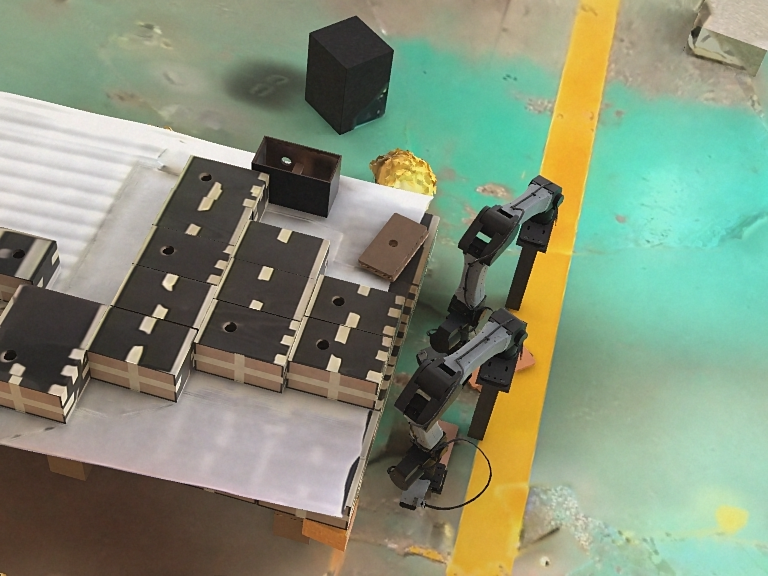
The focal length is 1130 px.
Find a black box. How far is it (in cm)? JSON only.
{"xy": [340, 73], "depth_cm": 344.5}
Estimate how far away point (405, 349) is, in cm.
309.3
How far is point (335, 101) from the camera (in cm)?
354.2
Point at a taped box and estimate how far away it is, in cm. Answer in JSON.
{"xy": [149, 283], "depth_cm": 267.7}
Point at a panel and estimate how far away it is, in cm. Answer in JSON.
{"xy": [382, 253], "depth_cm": 294.1}
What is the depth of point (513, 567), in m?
2.71
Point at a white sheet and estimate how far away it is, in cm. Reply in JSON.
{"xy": [135, 433], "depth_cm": 254.1}
